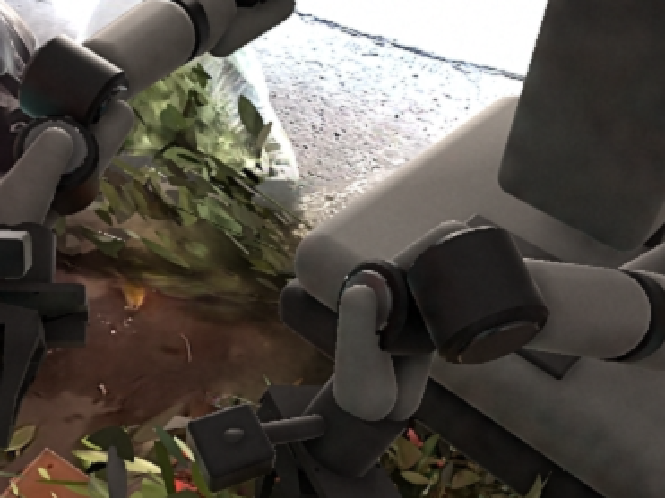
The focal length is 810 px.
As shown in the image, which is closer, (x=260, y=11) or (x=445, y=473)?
(x=260, y=11)

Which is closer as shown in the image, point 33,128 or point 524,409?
point 33,128

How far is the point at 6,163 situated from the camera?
3.179 ft

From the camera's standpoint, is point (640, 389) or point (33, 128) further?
point (640, 389)

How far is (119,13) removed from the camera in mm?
1323

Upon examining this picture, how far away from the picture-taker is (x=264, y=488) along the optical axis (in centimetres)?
54.4

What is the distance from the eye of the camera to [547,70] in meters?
0.81

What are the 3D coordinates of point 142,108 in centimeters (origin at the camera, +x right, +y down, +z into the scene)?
(-29.2, -21.5, 124.2)

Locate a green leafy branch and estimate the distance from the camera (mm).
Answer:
[146, 201], 1156 mm

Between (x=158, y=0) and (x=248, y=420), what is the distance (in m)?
0.39

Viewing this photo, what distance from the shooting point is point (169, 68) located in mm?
676

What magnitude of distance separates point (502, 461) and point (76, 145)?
0.56m

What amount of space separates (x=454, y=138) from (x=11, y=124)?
1.842ft

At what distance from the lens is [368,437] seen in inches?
19.53

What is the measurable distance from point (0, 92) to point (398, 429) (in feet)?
2.17

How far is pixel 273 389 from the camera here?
0.54 metres

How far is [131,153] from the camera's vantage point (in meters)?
1.29

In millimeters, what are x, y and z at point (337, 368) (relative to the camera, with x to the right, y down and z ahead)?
(3, 73, 494)
